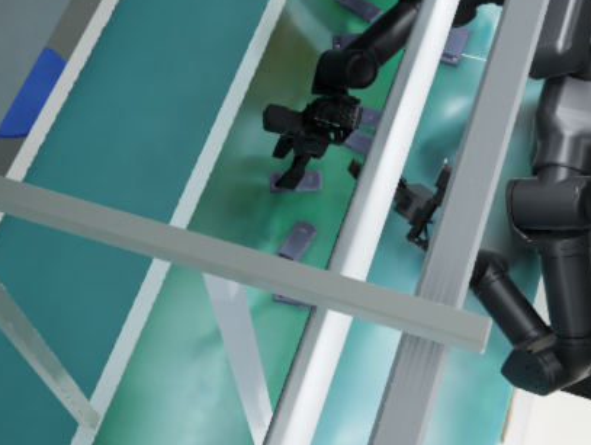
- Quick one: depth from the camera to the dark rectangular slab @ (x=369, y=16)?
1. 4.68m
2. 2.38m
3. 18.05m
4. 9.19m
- 2.
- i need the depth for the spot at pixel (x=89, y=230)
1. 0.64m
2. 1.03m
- 2.
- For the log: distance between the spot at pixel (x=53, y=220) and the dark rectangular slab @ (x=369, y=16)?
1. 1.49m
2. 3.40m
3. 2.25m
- 1.
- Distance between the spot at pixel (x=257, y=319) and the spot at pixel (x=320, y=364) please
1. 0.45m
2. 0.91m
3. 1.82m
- 2.
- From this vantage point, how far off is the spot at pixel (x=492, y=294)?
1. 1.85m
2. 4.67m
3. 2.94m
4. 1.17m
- 1.
